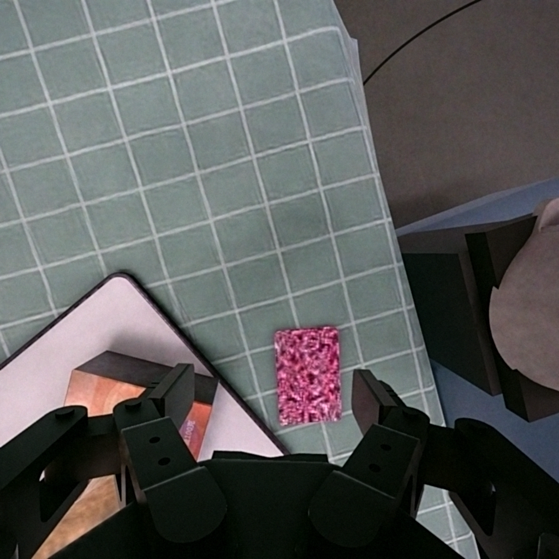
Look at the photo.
| true width of the pink rectangle (millimetres) | 55 |
| approx. length of the pink rectangle (millimetres) | 86 |
| distance from camera to the pink rectangle (millimetres) | 263 |
